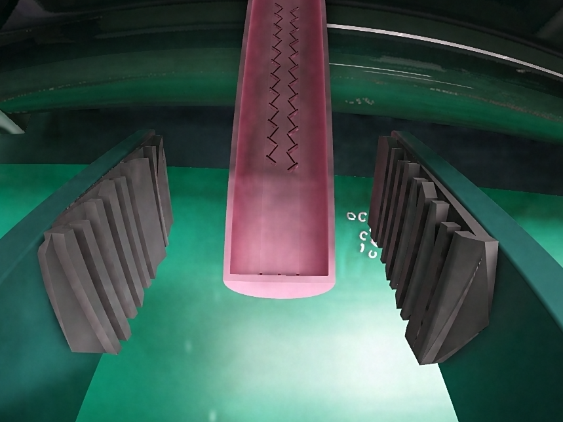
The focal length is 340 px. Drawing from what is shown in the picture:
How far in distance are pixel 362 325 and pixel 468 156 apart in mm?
140

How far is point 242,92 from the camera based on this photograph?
9.9 centimetres

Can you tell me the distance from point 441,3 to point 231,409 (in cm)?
23.4

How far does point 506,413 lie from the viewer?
0.026 meters

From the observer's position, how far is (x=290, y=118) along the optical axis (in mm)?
103

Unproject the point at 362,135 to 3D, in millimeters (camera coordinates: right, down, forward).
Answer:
(54, -51, 217)

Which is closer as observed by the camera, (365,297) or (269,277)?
(269,277)

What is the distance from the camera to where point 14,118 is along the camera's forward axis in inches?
6.69

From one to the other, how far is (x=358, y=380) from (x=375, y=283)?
0.057m

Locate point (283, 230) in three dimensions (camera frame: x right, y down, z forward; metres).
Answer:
(0.001, 0.005, 0.094)

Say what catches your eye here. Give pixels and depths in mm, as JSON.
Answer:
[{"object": "pink plastic rail", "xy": [300, 217], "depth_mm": 94}]

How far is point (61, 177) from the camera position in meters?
0.209

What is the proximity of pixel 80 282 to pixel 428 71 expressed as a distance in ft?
0.479

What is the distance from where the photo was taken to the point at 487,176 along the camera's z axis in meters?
0.208

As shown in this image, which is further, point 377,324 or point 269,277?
point 377,324

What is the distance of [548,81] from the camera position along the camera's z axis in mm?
122

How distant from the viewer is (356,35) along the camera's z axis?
0.406 feet

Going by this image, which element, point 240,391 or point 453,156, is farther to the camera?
point 453,156
